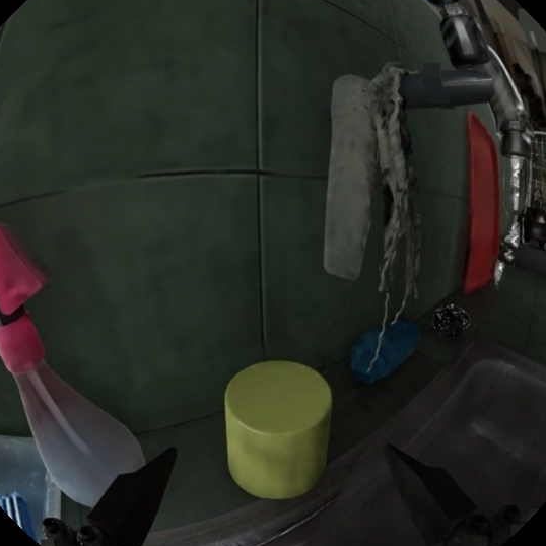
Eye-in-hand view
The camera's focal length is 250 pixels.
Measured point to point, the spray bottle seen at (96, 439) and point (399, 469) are 6.6 inches apart.
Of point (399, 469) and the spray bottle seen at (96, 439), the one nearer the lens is point (399, 469).
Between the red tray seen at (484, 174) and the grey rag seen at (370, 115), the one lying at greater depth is the red tray.
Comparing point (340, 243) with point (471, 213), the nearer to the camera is point (340, 243).
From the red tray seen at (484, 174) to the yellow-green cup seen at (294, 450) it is 27.3 inches.
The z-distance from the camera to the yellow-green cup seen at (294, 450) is 4.5 inches.
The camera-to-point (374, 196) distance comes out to 5.8 inches.
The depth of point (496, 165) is 18.2 inches.
